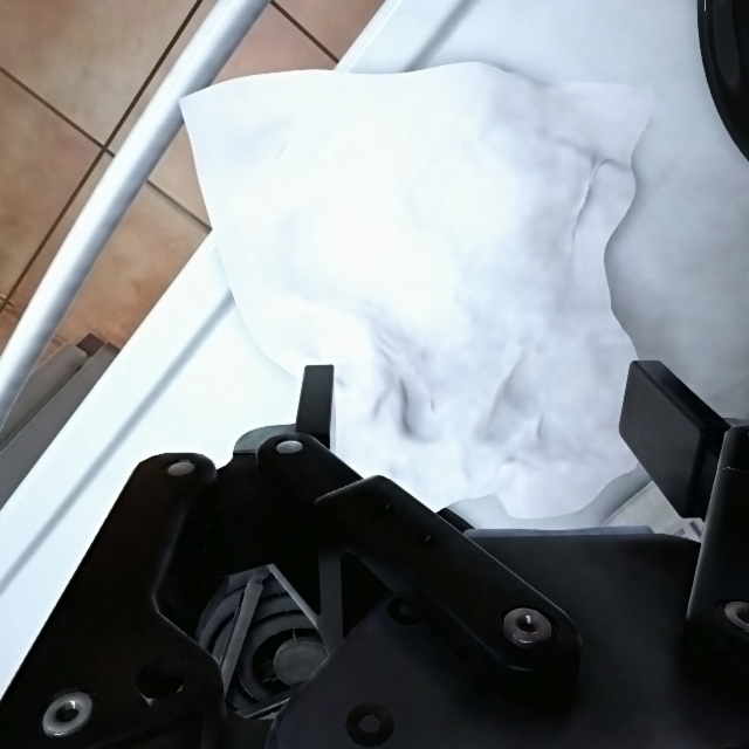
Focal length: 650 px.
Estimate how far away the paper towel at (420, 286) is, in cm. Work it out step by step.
Actual size ≈ 14.7 cm
Opposite edges: (227, 277), (609, 295)
Apparent size = √((609 - 227)² + (295 - 277)²) = 382 px
Distance = focal length × actual size / apparent size = 650 × 14.7 / 382 = 25.0 cm
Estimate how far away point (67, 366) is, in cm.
108.8
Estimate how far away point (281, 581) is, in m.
0.121
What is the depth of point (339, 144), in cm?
24.2
